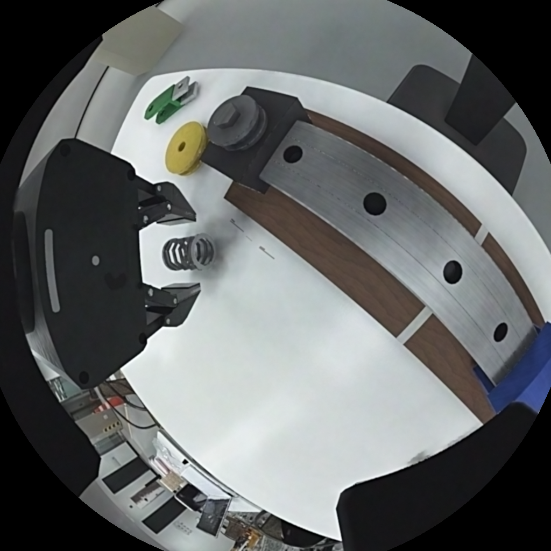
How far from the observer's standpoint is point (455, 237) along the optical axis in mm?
51

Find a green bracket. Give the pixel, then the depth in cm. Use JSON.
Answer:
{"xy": [169, 106], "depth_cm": 17.2}

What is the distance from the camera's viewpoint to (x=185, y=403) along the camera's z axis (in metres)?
0.233

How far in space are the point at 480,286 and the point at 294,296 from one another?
112mm

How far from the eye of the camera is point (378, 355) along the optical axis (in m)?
0.120

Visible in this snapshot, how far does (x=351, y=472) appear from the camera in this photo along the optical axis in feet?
0.450

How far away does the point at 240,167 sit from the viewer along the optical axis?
73mm

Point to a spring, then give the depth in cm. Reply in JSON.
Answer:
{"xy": [190, 245], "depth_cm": 13.8}

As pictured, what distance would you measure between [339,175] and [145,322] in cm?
9.8

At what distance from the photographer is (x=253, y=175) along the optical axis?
7.7cm

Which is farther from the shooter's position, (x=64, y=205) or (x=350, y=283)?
(x=350, y=283)

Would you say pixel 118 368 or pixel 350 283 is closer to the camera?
pixel 118 368

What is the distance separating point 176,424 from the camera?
27.1 centimetres

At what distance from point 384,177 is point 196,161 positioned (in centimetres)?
16.3

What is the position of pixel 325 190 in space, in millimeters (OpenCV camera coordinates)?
(18, -31, 70)

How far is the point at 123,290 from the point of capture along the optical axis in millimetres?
62

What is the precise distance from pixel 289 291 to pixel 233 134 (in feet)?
0.344

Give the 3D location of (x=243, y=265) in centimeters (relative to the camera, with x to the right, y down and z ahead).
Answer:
(-2.5, -0.8, 15.5)

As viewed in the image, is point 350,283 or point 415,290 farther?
point 350,283
